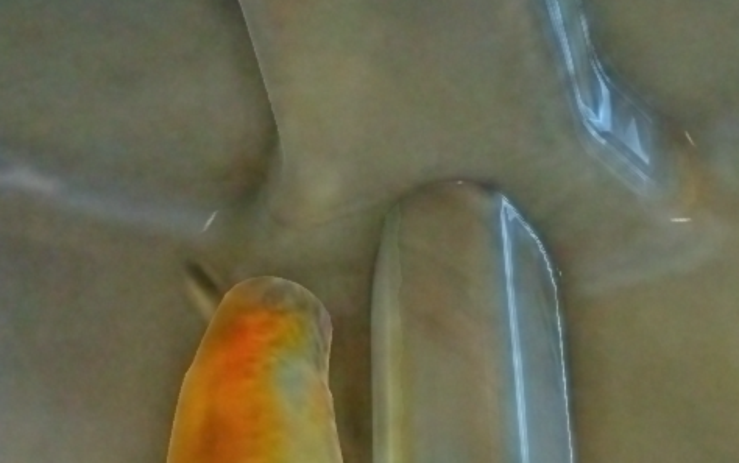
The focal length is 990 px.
What's the camera's distance to the surface at [370, 19], in cm? Round it.
Answer:
14 cm
What's the depth of the surface at [507, 272] in this frame, in cm? Round it.
Answer:
16 cm
At what distance from the camera does the surface at [730, 204] appear, in cm? Round it.
Answer:
17 cm
What is the distance between the camera and the surface at [162, 5], in cm? Round it.
Answer:
15 cm
Taking depth into account, what's the distance between the surface at [162, 5] and the surface at [370, 19], in cm? Round it.
Answer:
4 cm
